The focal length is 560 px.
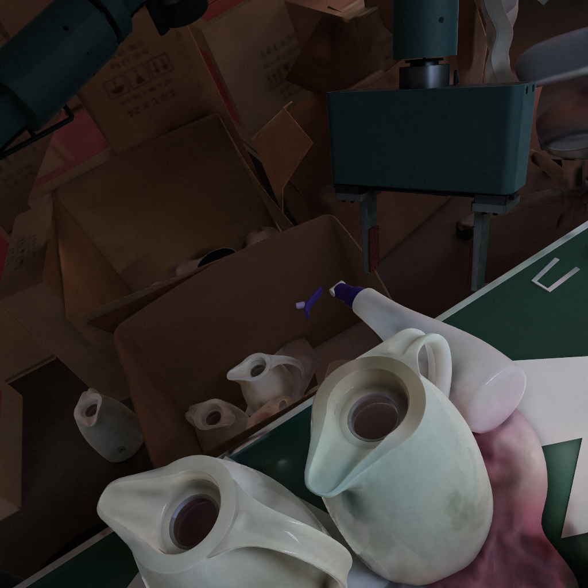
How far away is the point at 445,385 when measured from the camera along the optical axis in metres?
0.55

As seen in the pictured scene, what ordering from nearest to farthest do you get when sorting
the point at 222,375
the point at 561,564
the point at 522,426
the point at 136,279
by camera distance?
the point at 561,564 → the point at 522,426 → the point at 222,375 → the point at 136,279

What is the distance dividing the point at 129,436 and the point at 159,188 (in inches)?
31.35

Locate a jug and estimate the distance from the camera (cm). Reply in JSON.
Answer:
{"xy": [263, 375], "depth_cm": 144.5}

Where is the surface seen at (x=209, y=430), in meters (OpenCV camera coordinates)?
(-0.207, 0.335, 1.388)

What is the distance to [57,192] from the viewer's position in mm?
1774

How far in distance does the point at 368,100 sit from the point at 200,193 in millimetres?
1537

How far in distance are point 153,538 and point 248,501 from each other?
0.08 m

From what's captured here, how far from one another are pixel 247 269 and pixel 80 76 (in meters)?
0.96

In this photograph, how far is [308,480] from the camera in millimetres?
404

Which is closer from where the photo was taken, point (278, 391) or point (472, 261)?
point (472, 261)

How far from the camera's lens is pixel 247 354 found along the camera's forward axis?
1.59 m

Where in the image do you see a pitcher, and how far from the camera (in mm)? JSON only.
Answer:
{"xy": [399, 510], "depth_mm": 424}

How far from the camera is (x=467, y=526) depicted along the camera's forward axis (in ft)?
1.52

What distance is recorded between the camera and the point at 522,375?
1.815 ft

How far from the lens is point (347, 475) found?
402mm

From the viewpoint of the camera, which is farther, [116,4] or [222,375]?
[222,375]

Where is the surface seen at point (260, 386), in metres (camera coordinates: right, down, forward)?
(-0.086, 0.237, 1.450)

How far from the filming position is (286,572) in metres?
0.44
